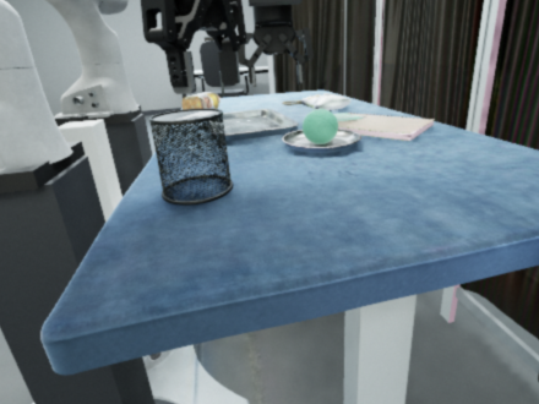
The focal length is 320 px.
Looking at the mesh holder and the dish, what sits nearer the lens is the mesh holder.
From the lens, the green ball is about 21 in away.
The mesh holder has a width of 3 in.
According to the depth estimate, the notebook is 23 in from the camera.
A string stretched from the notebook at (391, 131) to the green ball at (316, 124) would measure 6 in.
